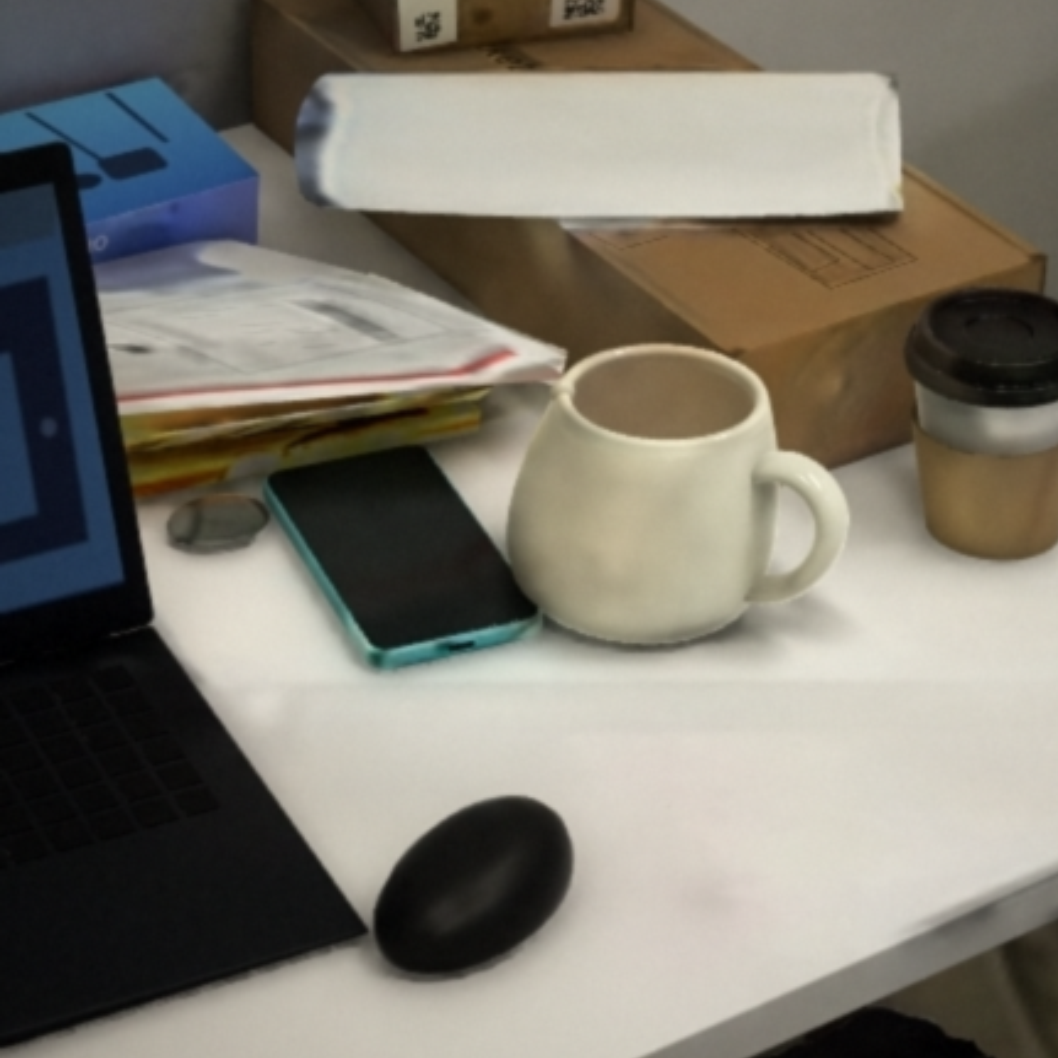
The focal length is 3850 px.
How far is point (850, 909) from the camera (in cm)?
151.4
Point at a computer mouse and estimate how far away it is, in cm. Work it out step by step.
Pixel: (445, 924)
Edge pixels: (432, 828), (513, 949)
Apparent span = sqrt((513 - 432)^2 + (949 - 828)^2) = 146 px
Actual span ≈ 5.9 cm
Distance from the camera = focal length * actual span / apparent span = 3850 * 5.9 / 146 = 155.6 cm
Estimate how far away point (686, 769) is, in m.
1.590
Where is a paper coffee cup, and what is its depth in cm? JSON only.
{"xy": [997, 511], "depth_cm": 171.6}
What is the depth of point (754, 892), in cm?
152.2
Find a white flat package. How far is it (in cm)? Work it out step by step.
Pixel: (661, 165)
Edge pixels: (294, 144), (900, 144)
Apparent span = 900 - 294 = 606 px
Actual span ≈ 29.7 cm
Distance from the camera = focal length * actual span / apparent span = 3850 * 29.7 / 606 = 188.7 cm
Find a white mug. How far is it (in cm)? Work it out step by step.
Pixel: (659, 465)
Edge pixels: (604, 351), (716, 628)
Apparent span = sqrt((716 - 604)^2 + (628 - 351)^2) = 299 px
Actual span ≈ 13.0 cm
Distance from the camera = focal length * actual span / apparent span = 3850 * 13.0 / 299 = 167.4 cm
